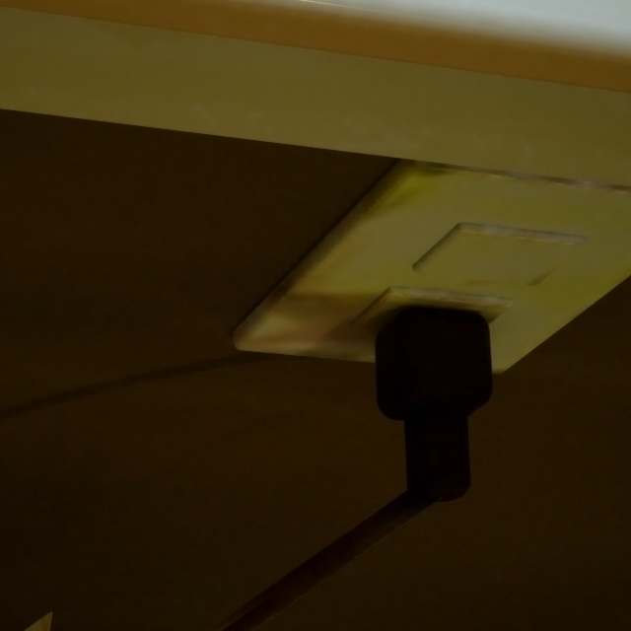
Question: Please tell me the depth of point <536, 219> as seen from the camera. Answer in cm. A rough figure will do. Write numbers in words.
Answer: fifty-four centimetres

Question: In terms of depth, which comes first from the camera: point <109, 393> or point <87, 572>?
Answer: point <109, 393>

Question: depth from camera for point <26, 413>
Answer in cm. A rough figure will do. Write numbers in words.
Answer: sixty-seven centimetres

Question: Taking depth into account, what's the distance between point <87, 572> and point <18, 220> in cm? A rough figure will do. Write numbers in words.
Answer: thirty centimetres

Question: Compared with point <18, 220>, is point <593, 107> closer to the camera?
Answer: yes

Question: Work out how far point <367, 304> is from the camera's viewpoint. Answer in cm. A rough figure will do. Write numbers in words.
Answer: fifty-nine centimetres

Question: How far off is point <26, 413> from point <109, 393> in cm? A rough figure will do. Write numbers in words.
Answer: three centimetres

Question: distance point <367, 304> and point <536, 219>
Answer in cm. A rough figure will do. Write numbers in words.
Answer: six centimetres

